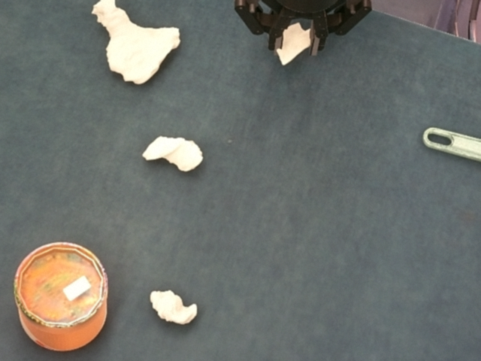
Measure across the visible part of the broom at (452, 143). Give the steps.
Physical size ≈ 2.2 cm
Edge pixels: (450, 153), (456, 133)
Size in pixels = √((456 - 450)² + (153 - 133)²) = 21 px
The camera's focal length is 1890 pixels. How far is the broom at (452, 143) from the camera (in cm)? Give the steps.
Distance = focal length · physical size / size in pixels = 1890 · 2.2 / 21 = 198.0 cm
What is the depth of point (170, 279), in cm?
179.8
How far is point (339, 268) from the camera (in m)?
1.812
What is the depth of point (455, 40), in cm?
192.9
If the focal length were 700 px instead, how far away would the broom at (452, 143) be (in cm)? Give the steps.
Distance = focal length · physical size / size in pixels = 700 · 2.2 / 21 = 73.3 cm
